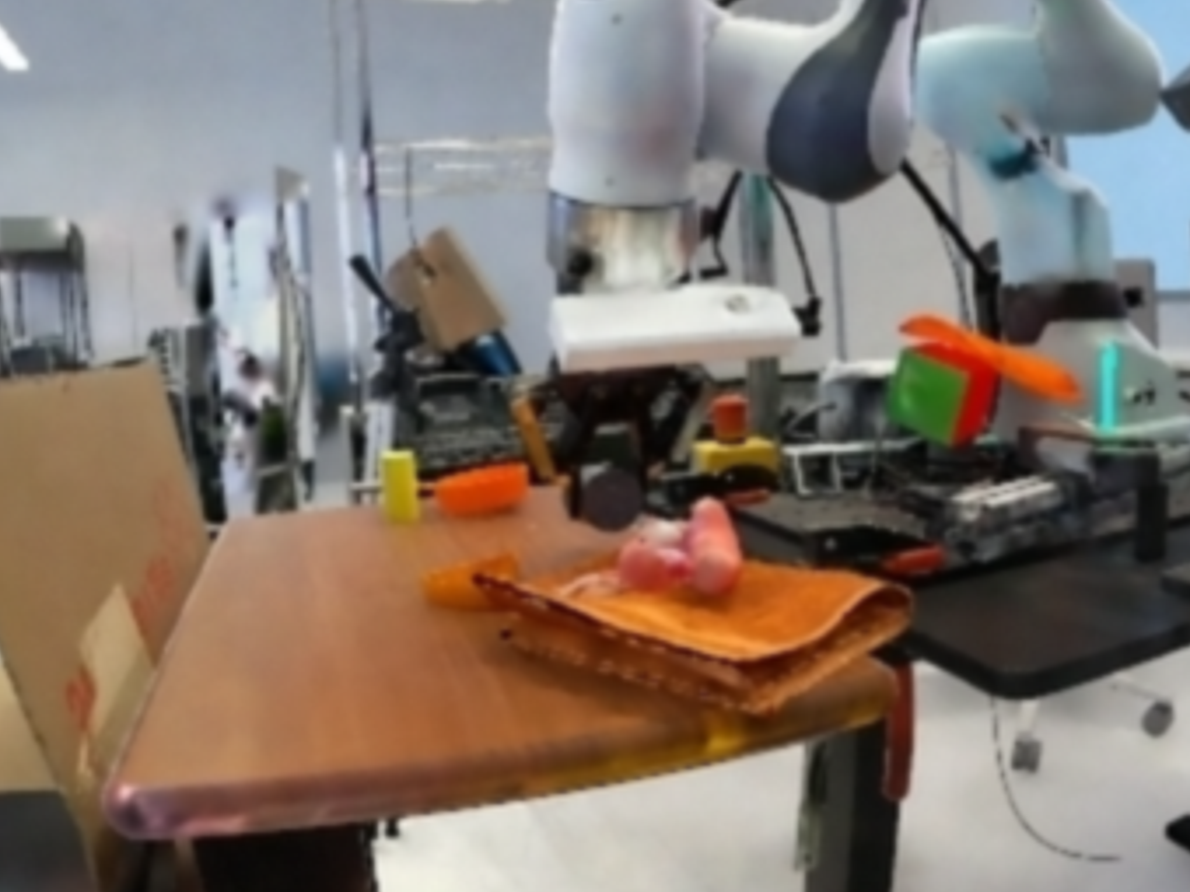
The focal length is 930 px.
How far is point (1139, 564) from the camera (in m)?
0.548
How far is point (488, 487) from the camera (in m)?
0.815
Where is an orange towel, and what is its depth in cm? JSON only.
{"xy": [778, 603], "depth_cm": 44.6}
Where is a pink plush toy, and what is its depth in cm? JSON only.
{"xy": [687, 547], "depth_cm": 45.5}
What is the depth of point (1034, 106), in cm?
69.3
